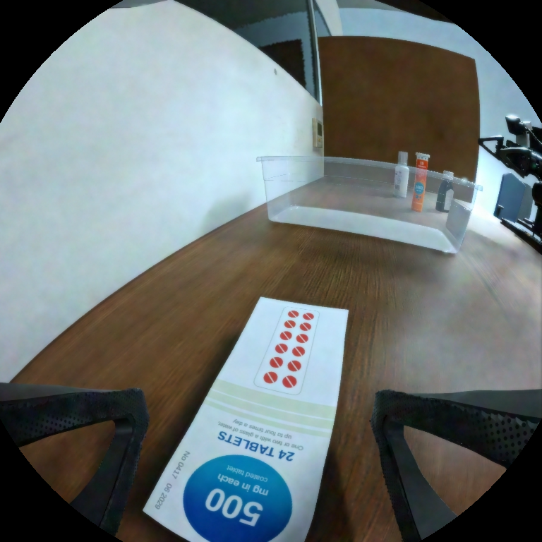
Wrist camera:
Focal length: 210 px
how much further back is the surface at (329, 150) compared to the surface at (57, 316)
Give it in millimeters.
768 mm
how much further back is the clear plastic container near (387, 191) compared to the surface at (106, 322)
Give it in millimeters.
83 mm
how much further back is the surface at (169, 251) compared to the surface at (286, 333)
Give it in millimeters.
139 mm
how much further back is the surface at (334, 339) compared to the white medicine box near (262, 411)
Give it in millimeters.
28 mm
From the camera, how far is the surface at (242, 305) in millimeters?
155 mm
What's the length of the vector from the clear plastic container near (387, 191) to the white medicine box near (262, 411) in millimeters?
256 mm
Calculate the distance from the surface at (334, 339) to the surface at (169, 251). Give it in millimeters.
218 mm
